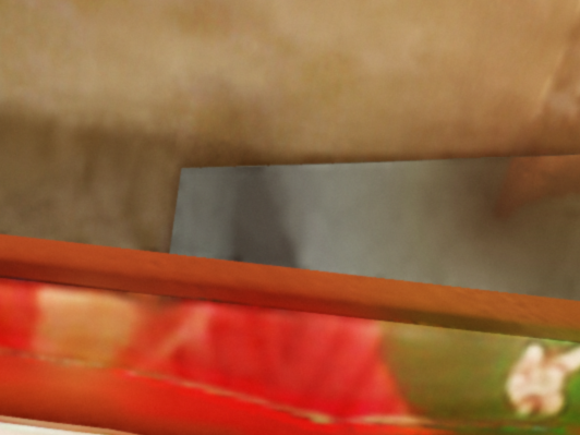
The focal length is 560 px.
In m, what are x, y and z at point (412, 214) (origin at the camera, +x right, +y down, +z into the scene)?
(0.088, -0.002, 0.408)

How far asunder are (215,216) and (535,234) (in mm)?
234

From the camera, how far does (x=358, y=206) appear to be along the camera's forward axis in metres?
0.403

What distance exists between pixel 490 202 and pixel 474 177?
2.3 cm

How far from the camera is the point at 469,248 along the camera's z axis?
42.0 centimetres

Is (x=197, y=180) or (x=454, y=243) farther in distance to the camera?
(x=454, y=243)

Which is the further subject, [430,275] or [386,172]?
[430,275]

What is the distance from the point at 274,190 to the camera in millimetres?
395

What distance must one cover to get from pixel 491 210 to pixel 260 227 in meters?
0.167

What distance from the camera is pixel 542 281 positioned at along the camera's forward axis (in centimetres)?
43.3

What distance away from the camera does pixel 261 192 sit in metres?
0.395

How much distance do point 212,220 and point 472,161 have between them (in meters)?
0.188

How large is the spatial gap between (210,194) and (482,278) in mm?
212

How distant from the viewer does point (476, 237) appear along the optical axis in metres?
0.417

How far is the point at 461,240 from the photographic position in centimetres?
41.7

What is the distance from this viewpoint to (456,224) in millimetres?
413

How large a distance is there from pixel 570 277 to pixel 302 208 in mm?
209

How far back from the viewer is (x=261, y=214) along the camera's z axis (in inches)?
15.74

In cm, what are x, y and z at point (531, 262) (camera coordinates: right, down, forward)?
(17.8, 3.3, 42.7)

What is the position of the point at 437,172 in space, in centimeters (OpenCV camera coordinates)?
(10.3, -3.1, 40.0)
